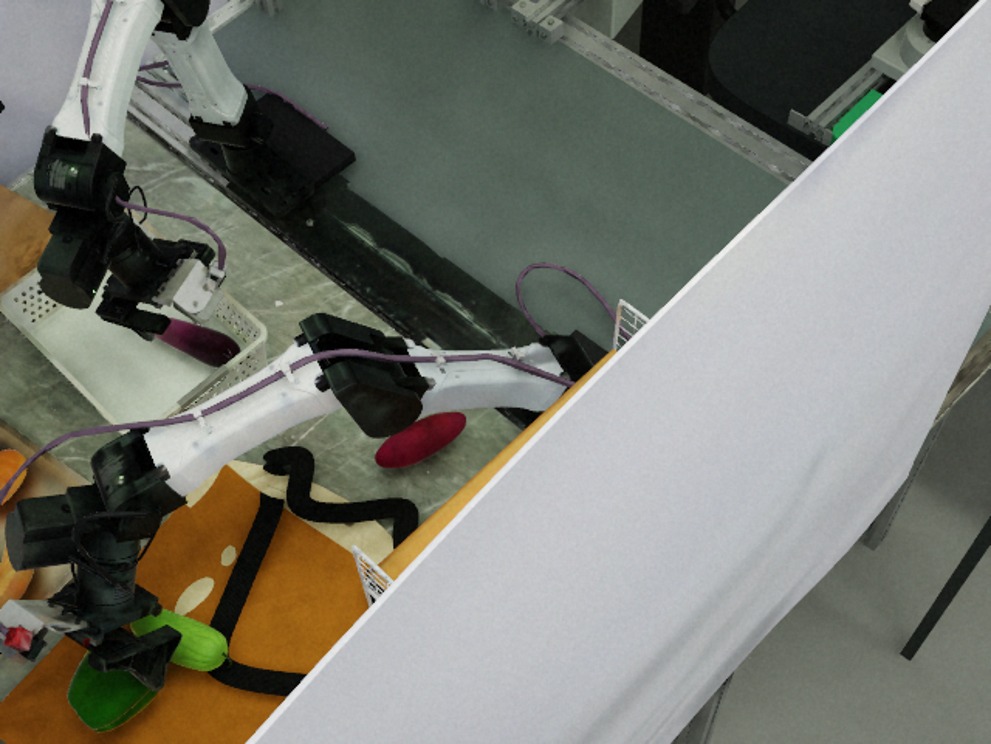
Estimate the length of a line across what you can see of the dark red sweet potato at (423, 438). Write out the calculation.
Real span ≈ 11.9 cm
Endpoints: (379, 465), (464, 414)
Span in the image = √((464 − 379)² + (465 − 414)²) = 99 px
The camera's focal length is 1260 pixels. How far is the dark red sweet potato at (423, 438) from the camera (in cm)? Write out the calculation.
Depth = focal length × real span ÷ span in the image = 1260 × 11.9 ÷ 99 = 151.5 cm
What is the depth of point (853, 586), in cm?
219.2
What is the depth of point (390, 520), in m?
1.472
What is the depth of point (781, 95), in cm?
216.8
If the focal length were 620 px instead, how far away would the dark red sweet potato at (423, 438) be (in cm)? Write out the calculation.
Depth = focal length × real span ÷ span in the image = 620 × 11.9 ÷ 99 = 74.5 cm
